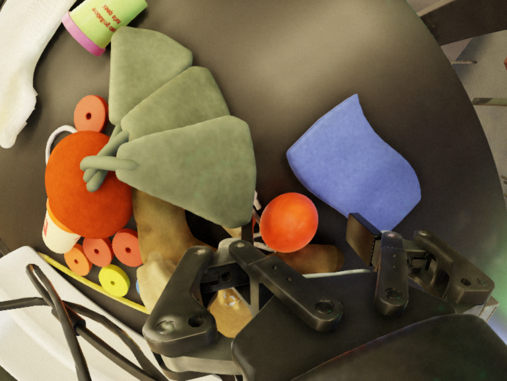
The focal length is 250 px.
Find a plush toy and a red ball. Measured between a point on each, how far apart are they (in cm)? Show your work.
Plush toy: pixel (88, 170), depth ~ 11.8 cm
Red ball: pixel (299, 223), depth ~ 15.1 cm
Difference in the image plane ~ 12.7 cm
Depth difference = 15.1 - 11.8 = 3.3 cm
Straight-line distance = sqrt(difference in the image plane**2 + depth difference**2) = sqrt(12.7**2 + 3.3**2) = 13.1 cm
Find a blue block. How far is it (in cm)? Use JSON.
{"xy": [356, 169], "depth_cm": 17.5}
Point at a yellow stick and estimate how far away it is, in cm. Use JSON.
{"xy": [51, 260], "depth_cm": 21.1}
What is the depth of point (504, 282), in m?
0.26
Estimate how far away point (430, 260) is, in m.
0.11
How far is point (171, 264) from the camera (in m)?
0.16
